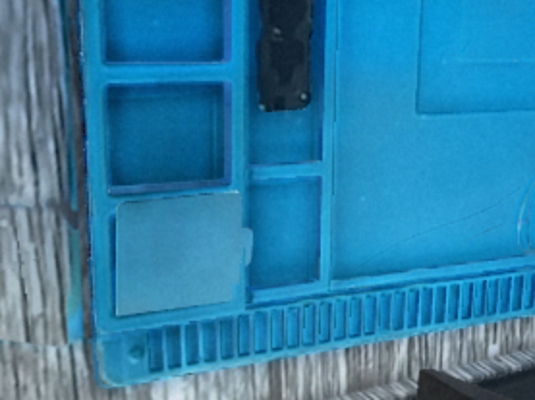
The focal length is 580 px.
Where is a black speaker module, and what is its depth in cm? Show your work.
Position in the image: (286, 76)
Edges: (257, 5), (312, 4)
Size in pixels = sqrt((312 - 257)^2 + (5 - 4)^2) = 55 px
Real size: about 1.9 cm
Depth = focal length * real size / size in pixels = 580 * 1.9 / 55 = 20.0 cm
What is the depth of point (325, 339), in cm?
22.8
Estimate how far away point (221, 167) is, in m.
0.203
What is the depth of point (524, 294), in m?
0.252
